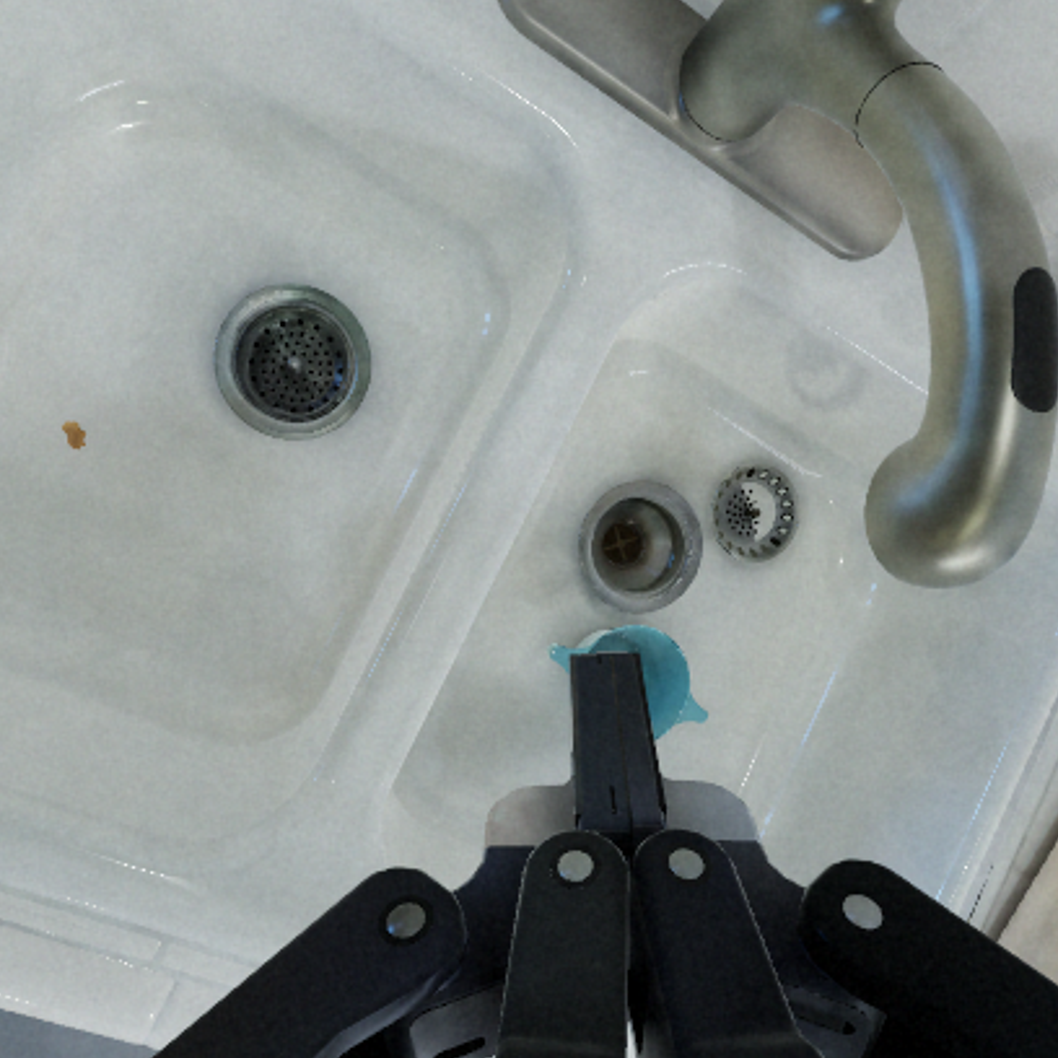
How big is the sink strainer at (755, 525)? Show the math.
Real size ≈ 8.6 cm
Opposite edges: (755, 464), (755, 562)
Size in the image = 562 − 464 = 98 px
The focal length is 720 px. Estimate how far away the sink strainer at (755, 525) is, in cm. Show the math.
Distance from the camera = focal length × real size ÷ size in the image = 720 × 8.6 ÷ 98 = 63.2 cm
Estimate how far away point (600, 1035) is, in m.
0.066
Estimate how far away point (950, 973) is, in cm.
7.1
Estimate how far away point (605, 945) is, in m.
0.074
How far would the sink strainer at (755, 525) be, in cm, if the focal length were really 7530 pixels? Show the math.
Distance from the camera = focal length × real size ÷ size in the image = 7530 × 8.6 ÷ 98 = 660.8 cm
